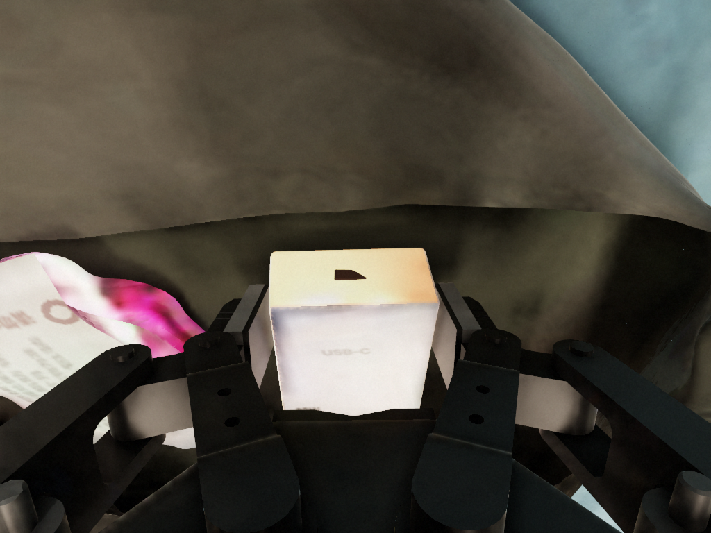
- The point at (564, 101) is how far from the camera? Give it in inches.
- 4.2 inches
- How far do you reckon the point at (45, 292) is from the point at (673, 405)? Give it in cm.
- 16.6 centimetres
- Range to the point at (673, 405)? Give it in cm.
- 8.5 centimetres
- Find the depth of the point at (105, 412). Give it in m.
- 0.090 metres
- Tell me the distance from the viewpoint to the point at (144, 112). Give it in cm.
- 12.2 centimetres
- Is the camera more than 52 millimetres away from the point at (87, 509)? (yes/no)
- yes
